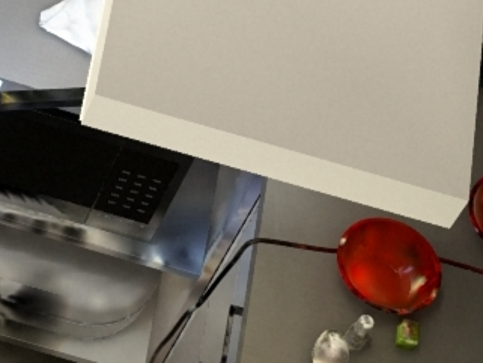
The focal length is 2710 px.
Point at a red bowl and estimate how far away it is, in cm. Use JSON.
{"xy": [405, 270], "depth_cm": 420.3}
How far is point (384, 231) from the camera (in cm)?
420.0
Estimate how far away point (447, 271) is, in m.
4.238
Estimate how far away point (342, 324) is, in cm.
413.0
